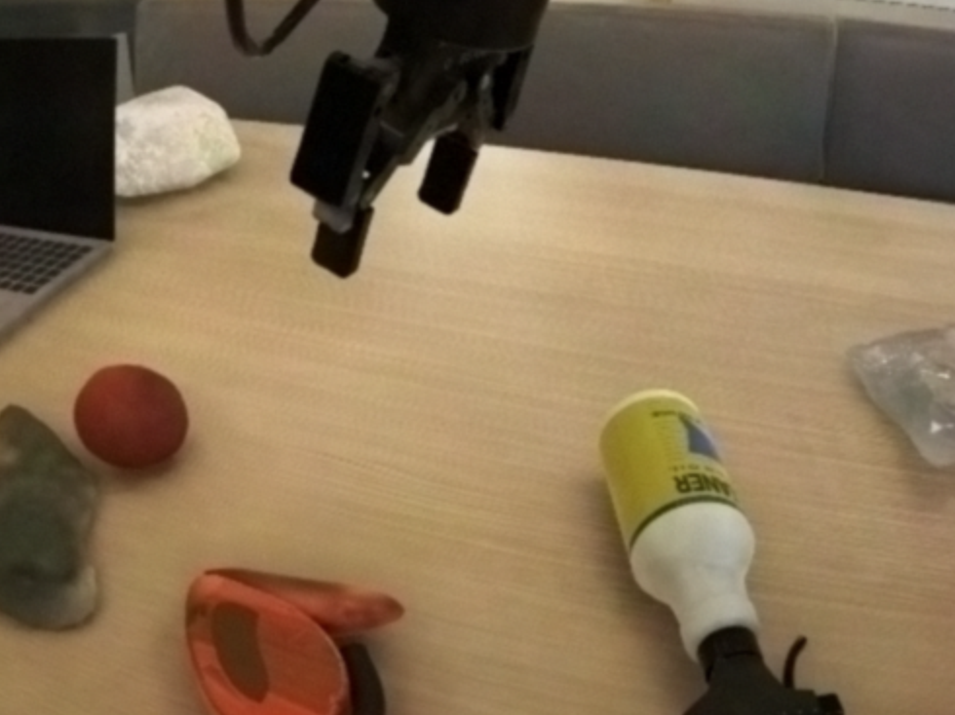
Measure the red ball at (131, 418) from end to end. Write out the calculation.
Actual size ≈ 7.0 cm
Edge pixels: (131, 364), (131, 469)
Size in pixels = 469 − 364 = 105 px
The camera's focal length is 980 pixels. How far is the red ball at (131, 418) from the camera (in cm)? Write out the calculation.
Distance from the camera = focal length × actual size ÷ size in pixels = 980 × 7.0 ÷ 105 = 65.3 cm
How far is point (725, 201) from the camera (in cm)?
102.9
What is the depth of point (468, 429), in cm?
67.8
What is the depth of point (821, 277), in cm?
86.8
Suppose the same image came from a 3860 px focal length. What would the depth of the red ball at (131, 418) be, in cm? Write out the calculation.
Distance from the camera = focal length × actual size ÷ size in pixels = 3860 × 7.0 ÷ 105 = 257.3 cm
